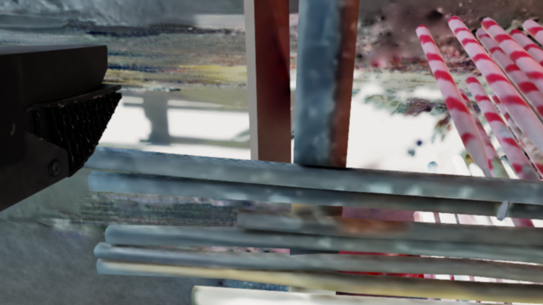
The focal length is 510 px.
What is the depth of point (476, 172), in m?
0.573
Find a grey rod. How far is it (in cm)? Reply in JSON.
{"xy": [355, 182], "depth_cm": 23.7}
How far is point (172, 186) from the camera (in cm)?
25.0
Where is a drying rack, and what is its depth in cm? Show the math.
Location: (319, 56)
Edges: (298, 15), (357, 20)
Size in pixels = sqrt((357 - 298)^2 + (20 - 15)^2) = 59 px
True size: about 2.6 cm
Distance from the camera = focal length * true size / size in pixels = 510 * 2.6 / 59 = 22.5 cm
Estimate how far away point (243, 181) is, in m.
0.242
